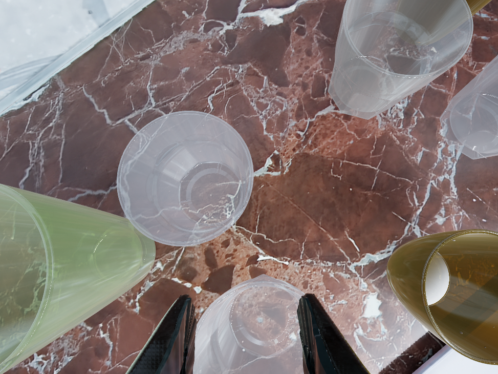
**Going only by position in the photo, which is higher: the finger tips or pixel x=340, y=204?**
pixel x=340, y=204

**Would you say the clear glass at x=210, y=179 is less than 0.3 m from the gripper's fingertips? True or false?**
true

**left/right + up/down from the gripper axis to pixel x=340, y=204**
right 0.082 m / down 0.054 m

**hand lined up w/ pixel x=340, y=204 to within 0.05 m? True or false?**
false

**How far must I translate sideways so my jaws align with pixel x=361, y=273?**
right 0.096 m

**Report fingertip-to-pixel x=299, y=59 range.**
0.251 m

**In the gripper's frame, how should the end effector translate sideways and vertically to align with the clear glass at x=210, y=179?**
left 0.035 m / down 0.034 m

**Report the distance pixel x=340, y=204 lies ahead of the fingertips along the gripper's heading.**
0.146 m

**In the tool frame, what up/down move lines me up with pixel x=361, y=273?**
down 0.100 m

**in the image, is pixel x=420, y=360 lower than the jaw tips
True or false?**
true

